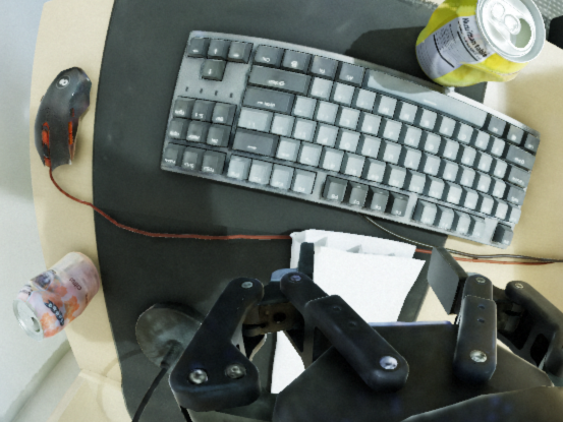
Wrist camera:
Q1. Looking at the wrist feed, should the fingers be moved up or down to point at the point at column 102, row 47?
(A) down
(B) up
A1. B

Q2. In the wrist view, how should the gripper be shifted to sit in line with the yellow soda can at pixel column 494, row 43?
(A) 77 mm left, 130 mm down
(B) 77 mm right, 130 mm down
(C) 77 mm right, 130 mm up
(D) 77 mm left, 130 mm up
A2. C

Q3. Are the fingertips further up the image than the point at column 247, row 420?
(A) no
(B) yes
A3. B

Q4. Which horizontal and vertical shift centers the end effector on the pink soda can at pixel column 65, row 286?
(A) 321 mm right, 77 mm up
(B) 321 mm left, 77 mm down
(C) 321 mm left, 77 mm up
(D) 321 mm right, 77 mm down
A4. B

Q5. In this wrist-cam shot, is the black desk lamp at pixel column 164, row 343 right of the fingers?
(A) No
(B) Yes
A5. A

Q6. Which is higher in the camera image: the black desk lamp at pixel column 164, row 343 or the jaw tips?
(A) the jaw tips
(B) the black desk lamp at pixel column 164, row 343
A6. A

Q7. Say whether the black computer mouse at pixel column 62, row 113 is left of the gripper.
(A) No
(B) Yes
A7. B

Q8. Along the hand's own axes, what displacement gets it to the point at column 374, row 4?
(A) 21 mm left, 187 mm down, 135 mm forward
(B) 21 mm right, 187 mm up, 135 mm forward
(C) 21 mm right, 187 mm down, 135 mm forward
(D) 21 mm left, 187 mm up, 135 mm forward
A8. B

